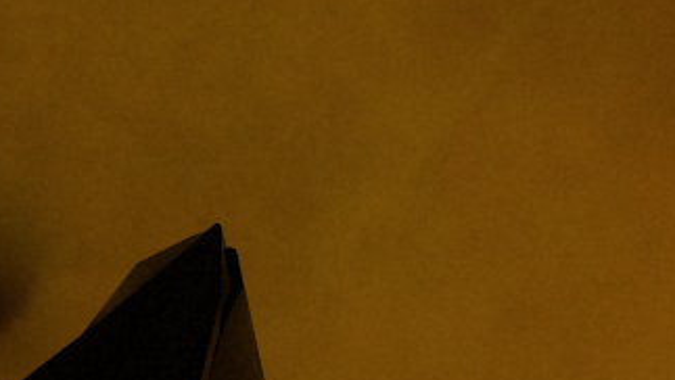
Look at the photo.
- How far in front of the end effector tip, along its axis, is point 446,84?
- 0.106 m
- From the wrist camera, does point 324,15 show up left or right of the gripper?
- Left
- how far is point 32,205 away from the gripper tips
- 0.144 m
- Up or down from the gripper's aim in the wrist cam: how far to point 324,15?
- Up by 0.010 m
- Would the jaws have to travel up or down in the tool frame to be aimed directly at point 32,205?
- Down
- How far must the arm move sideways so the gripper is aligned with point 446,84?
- Left by 0.007 m
